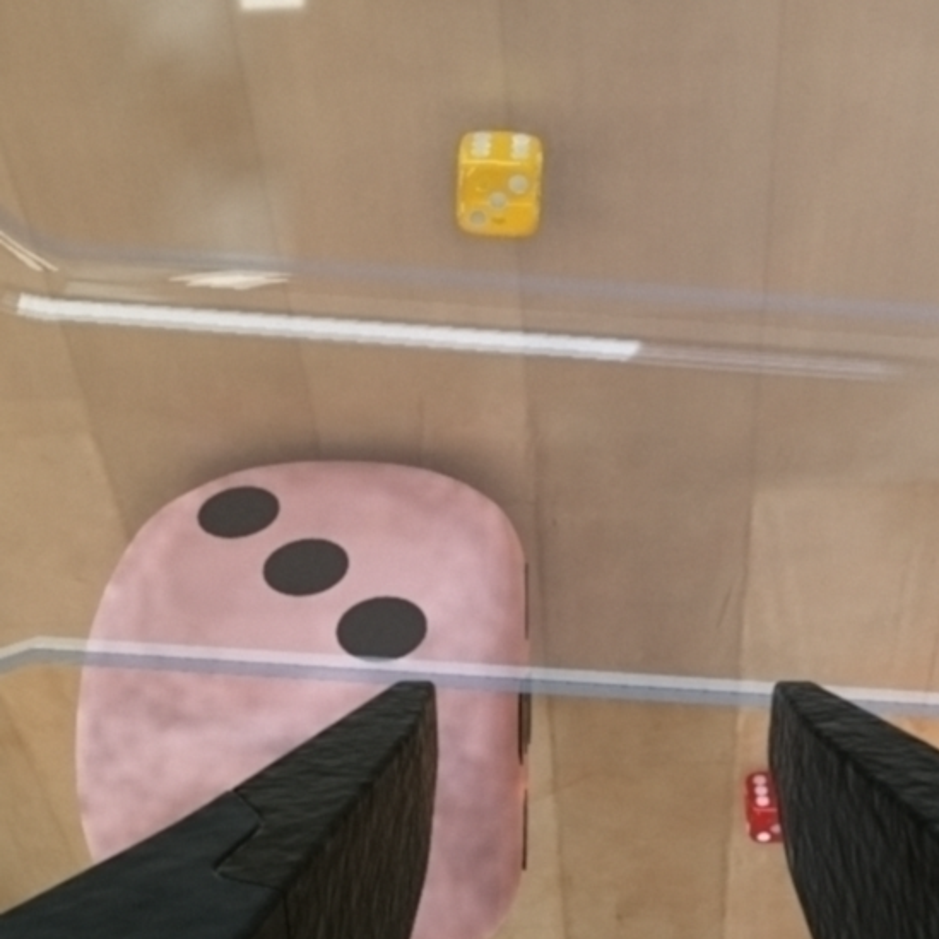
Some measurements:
Input: How far forward must the end effector still travel before its fingertips come level with the tiny yellow die seen at (495, 185), in m? No need to be exact.
Output: 0.10 metres
Input: Fingertips to the spot at pixel (688, 719): how far, in m? No need to be exact.
Output: 0.19 metres
Input: how far to the spot at pixel (643, 726) from the fingertips
In m, please. No need to be exact.
Output: 0.19 metres
Input: need to line up on the tiny yellow die seen at (495, 185), how much each way
In m, please. No need to be exact.
Output: left by 0.01 metres, up by 0.04 metres
